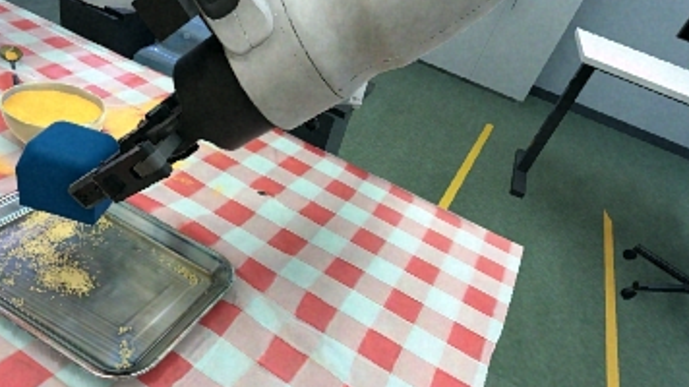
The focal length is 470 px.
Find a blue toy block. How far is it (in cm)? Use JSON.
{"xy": [39, 175], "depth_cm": 36.6}
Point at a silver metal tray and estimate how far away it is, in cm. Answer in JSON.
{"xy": [142, 277], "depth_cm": 47.5}
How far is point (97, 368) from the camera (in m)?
0.38
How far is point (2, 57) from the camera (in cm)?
71.9
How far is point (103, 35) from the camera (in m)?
0.99
